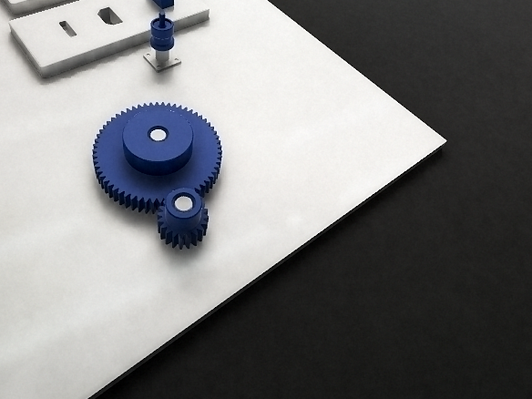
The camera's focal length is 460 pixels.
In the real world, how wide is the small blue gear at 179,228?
about 0.022 m
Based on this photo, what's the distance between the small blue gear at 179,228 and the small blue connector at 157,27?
about 0.122 m
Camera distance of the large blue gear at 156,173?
about 0.210 m
